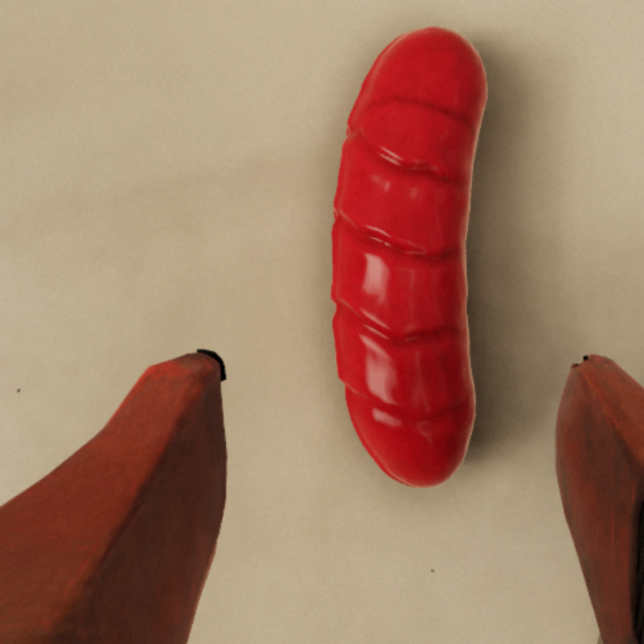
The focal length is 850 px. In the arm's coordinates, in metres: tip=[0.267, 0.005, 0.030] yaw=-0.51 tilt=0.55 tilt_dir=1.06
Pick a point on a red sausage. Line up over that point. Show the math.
Red sausage: pixel (408, 266)
Spot straight below the gripper: (393, 395)
Offset right in the image ~ 0.003 m
Offset up in the image ~ 0.025 m
Image right, in the arm's axes = (cos(yaw), sin(yaw)) = (cos(-0.51), sin(-0.51)) = (0.873, -0.488)
Image up, in the arm's axes = (-sin(yaw), cos(yaw)) = (0.488, 0.873)
Move = offset right * image right + offset up * image up = 0.003 * (0.873, -0.488) + 0.025 * (0.488, 0.873) = (0.015, 0.020) m
Goal = tip + move = (0.267, 0.005) + (0.015, 0.020) = (0.282, 0.025) m
Distance to move = sqrt(0.015**2 + 0.020**2) = 0.025 m
Lined up already (within 0.02 m)? 0.025 >= 0.02, so no
